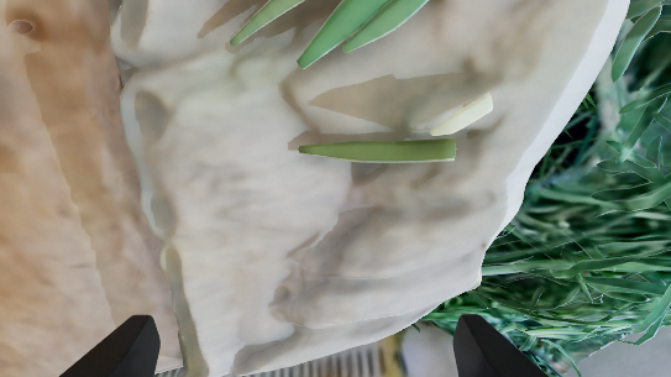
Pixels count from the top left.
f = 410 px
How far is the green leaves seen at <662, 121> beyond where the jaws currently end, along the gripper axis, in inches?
In the pointing direction, the distance still to close between the jaws and the green leaves seen at <662, 121> is 6.7 in.
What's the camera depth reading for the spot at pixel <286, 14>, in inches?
The camera's distance to the spot at pixel <286, 14> comes out to 4.2 in.
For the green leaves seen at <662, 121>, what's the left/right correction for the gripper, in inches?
The lateral shift required before the jaws line up with the green leaves seen at <662, 121> is 8.1 in right.
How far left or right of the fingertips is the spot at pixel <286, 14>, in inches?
The left-right offset of the spot at pixel <286, 14> with respect to the end effector is 0.2 in left.
